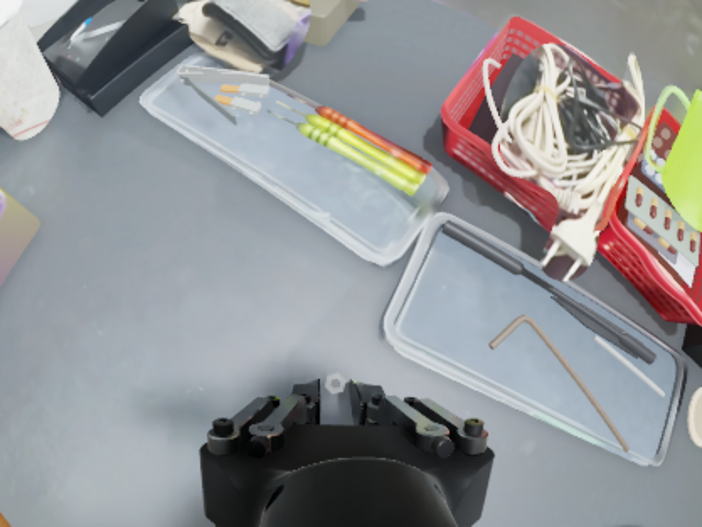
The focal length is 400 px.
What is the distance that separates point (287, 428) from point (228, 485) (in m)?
0.03

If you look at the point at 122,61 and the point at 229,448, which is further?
the point at 122,61

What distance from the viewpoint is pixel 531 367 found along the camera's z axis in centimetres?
24.1

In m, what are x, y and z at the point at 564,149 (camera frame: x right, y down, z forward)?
(0.142, -0.077, 0.236)

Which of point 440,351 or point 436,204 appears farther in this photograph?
point 436,204

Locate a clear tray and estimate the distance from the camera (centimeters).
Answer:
(465, 298), 25.4 centimeters

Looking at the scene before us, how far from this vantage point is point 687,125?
0.23 metres

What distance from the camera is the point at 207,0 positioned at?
299 millimetres

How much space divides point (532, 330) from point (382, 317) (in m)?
0.10

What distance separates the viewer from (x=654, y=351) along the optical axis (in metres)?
0.25

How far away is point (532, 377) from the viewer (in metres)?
0.24

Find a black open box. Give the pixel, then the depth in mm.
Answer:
(83, 56), 284 mm

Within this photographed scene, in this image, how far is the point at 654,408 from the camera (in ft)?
0.78

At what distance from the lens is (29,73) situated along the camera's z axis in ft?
0.76

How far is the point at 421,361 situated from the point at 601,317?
0.473 ft

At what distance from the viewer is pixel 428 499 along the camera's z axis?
73 mm

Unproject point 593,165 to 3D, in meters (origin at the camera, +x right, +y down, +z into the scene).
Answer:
(0.164, -0.068, 0.235)

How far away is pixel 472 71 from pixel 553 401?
237 millimetres
